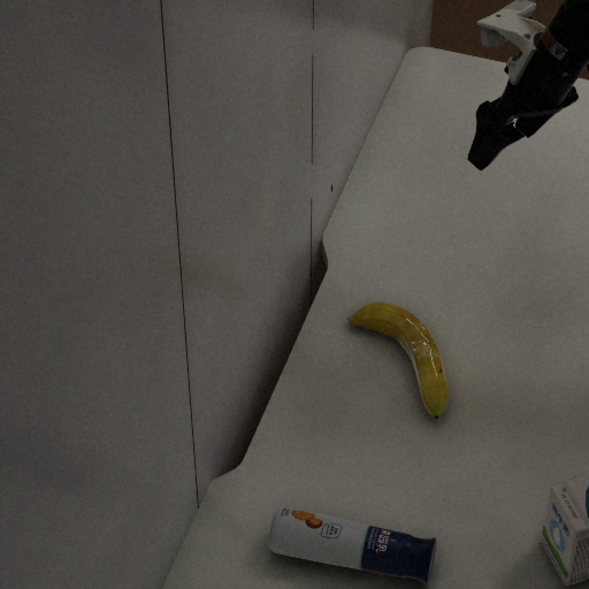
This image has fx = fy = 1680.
Given 0.7 meters, is point (189, 421) nearer the camera than that?
a: Yes b: No
Answer: b
Does the yellow banana seen at (434, 384) sit beyond the 3.1 meters mark from the camera?
a: No b: Yes
Answer: a
Give the depth of point (576, 568) relative to the camera.
a: 1.76 meters b: 2.92 meters
Answer: a
Tell me how far into the scene point (410, 27) sits, measured from the camera.
a: 1.13 meters b: 2.34 meters
Answer: b
I want to know how far point (222, 265) is from the camera.
a: 0.97 meters b: 1.70 meters c: 0.55 meters d: 0.31 meters
Answer: b
In the actual world, the yellow banana seen at (434, 384) is how far from point (380, 377)?
a: 0.13 meters b: 0.08 meters
Answer: b
